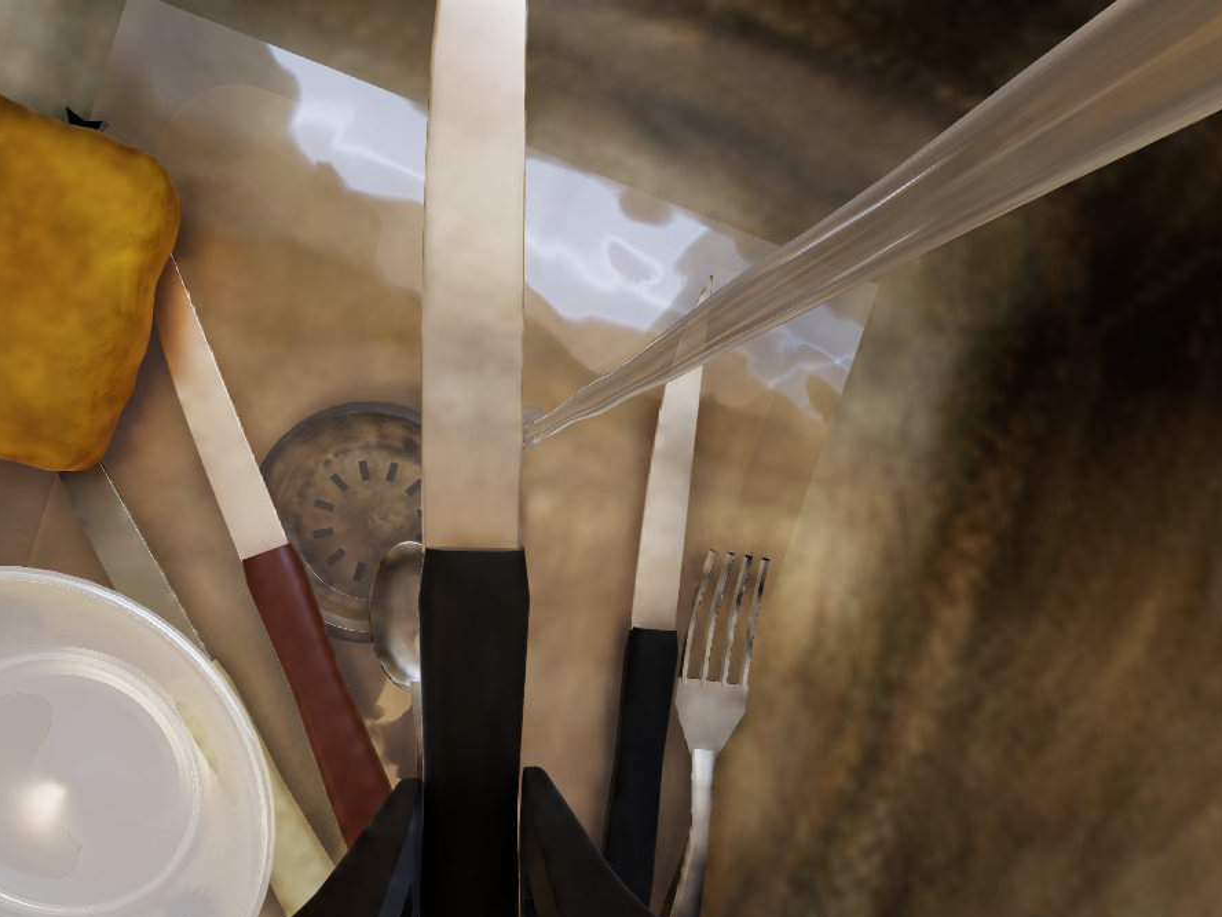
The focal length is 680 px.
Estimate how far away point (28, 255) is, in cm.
15.7
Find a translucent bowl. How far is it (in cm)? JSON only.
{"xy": [113, 855], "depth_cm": 19.3}
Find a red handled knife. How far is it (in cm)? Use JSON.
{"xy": [264, 550], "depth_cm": 19.1}
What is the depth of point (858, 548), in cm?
20.6
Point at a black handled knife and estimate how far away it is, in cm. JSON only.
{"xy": [472, 138], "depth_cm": 8.7}
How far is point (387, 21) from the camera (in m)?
0.188
